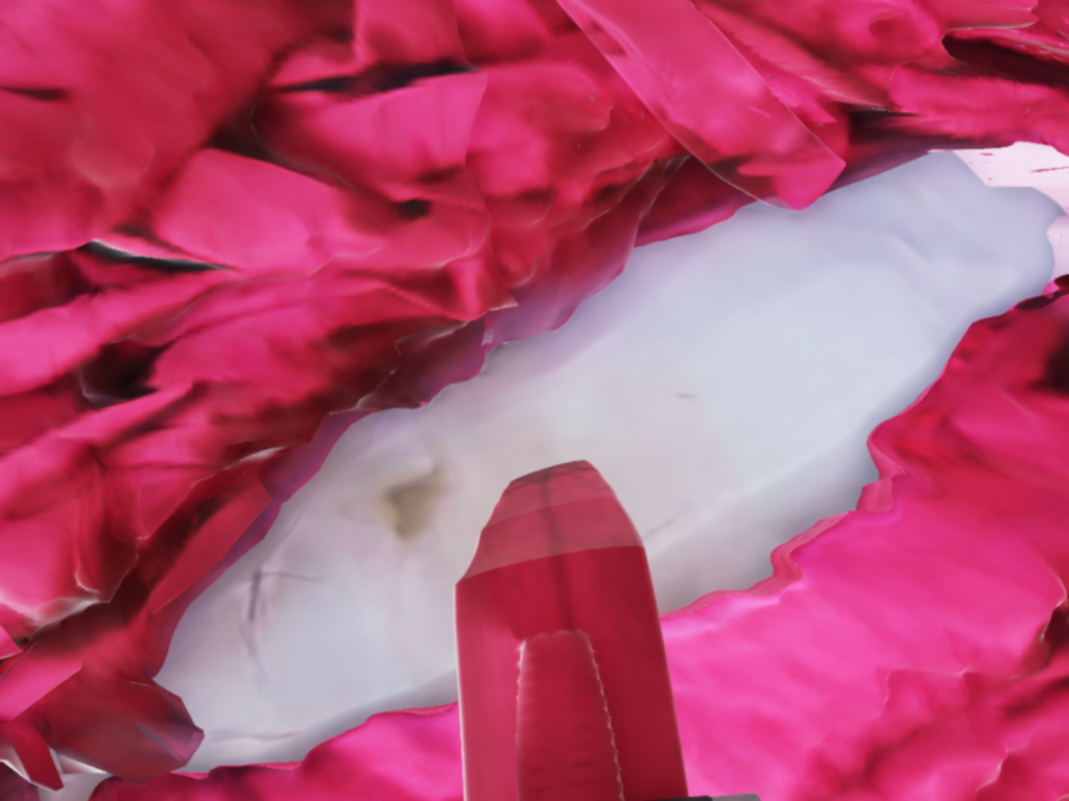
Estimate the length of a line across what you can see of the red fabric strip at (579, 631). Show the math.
True size ≈ 2.6 cm
Endpoints: (455, 639), (660, 627)
Size in the image = sqrt((660 - 455)^2 + (639 - 627)^2) = 205 px
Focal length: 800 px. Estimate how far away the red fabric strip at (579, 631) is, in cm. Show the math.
Depth = focal length * true size / size in the image = 800 * 2.6 / 205 = 10.1 cm
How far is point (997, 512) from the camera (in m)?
0.207
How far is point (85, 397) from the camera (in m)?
0.212
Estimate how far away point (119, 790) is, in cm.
24.7
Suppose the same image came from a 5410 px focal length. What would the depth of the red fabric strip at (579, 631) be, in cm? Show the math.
Depth = focal length * true size / size in the image = 5410 * 2.6 / 205 = 68.6 cm
